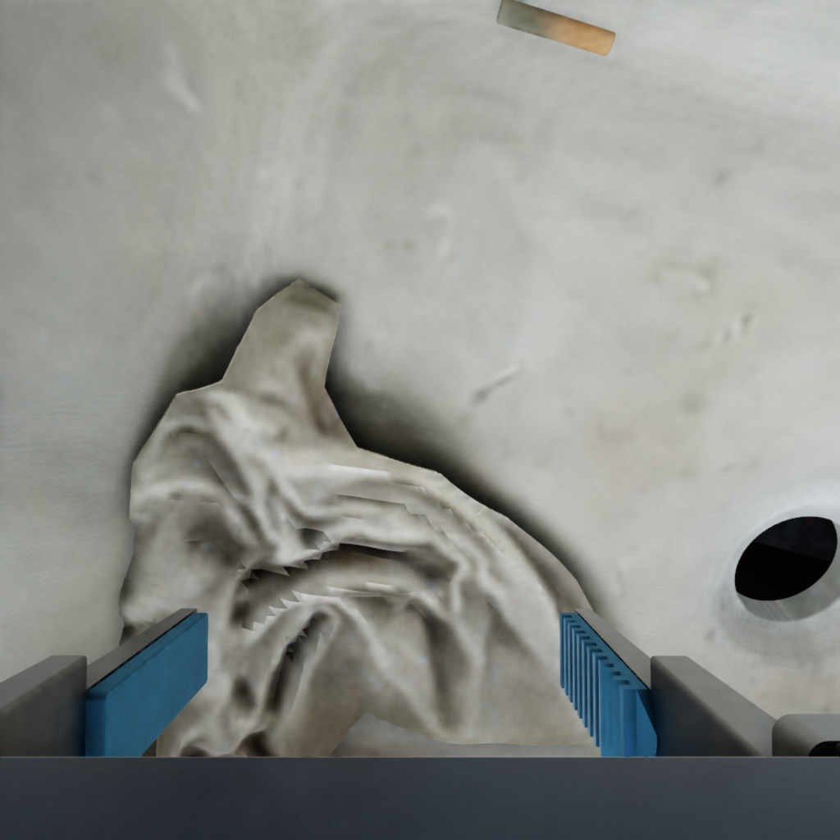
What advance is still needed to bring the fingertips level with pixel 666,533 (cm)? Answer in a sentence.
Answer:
Counting only the direction the gripper points, pixel 666,533 is ahead of the jaw tips by 4.3 cm.
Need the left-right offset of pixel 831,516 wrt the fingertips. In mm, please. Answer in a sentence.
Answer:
To line the gripper up with pixel 831,516, it needs to move 134 mm to the right.
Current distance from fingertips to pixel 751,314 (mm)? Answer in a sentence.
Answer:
Distance from the claw tips to pixel 751,314 is estimated at 122 mm.
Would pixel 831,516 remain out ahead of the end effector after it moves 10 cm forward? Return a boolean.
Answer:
false
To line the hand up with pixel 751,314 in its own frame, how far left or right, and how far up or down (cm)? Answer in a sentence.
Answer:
The in-plane displacement from the gripper axis to pixel 751,314 amounts to 9.2 cm to the right and 7.9 cm up.
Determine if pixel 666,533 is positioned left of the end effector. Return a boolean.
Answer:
false
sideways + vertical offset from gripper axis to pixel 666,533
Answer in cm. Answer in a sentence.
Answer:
To center pixel 666,533 on the tool axis, the gripper moves 8.0 cm to the right and 2.0 cm up.
